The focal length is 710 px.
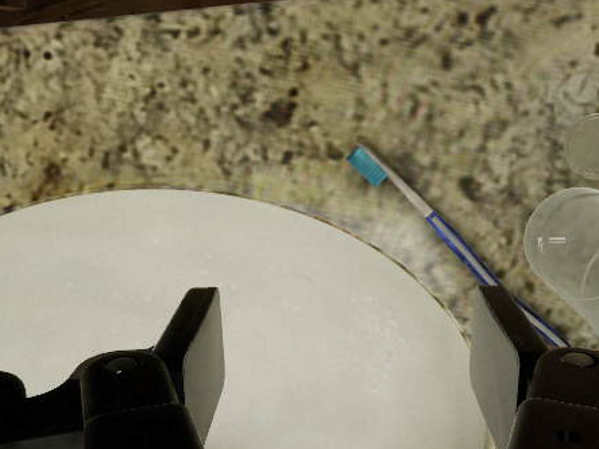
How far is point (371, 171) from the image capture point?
0.393 meters

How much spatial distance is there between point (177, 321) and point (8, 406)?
0.036m

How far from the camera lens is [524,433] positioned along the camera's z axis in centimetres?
7.4

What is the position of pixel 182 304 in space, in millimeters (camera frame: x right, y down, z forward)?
(-22, 15, 136)

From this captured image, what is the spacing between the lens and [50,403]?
10.5 centimetres

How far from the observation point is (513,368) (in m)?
0.112

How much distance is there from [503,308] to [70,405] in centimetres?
7.5

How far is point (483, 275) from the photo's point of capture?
404 millimetres

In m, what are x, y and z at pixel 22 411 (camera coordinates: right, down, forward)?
(-0.038, 0.026, 0.099)

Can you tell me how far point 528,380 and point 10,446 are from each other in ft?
0.246

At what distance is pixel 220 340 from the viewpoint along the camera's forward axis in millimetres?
148

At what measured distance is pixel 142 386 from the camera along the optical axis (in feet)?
0.316

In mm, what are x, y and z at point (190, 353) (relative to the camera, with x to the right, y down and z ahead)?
(-18, 21, 117)

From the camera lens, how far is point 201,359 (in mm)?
126

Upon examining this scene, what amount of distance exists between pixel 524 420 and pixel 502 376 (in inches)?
1.72

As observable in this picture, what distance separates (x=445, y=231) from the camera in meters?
0.399
